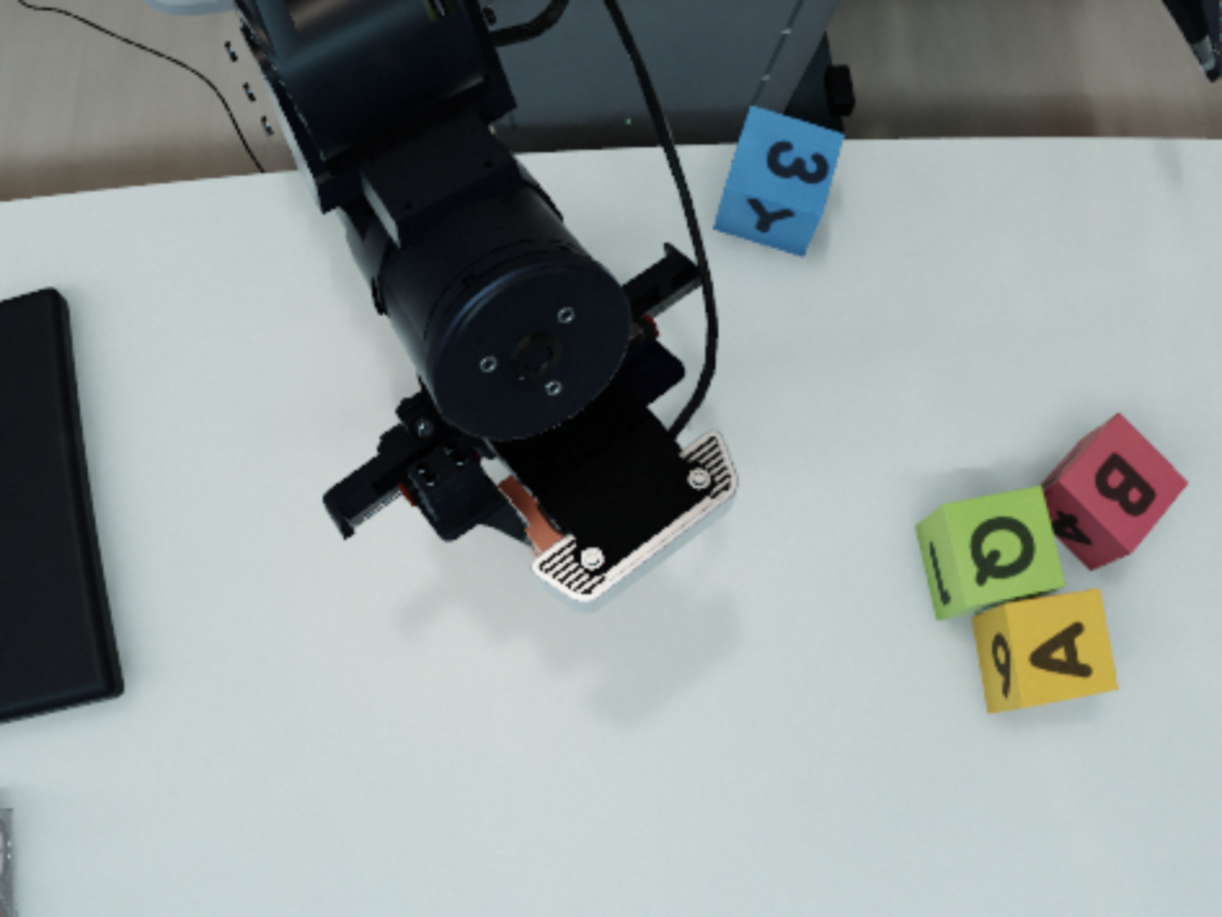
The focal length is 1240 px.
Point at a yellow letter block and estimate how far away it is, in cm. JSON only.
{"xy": [1019, 649], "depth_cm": 54.6}
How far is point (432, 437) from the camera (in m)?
0.447
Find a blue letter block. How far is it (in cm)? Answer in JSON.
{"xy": [768, 187], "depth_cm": 59.6}
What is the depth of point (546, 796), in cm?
54.7
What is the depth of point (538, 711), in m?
0.558
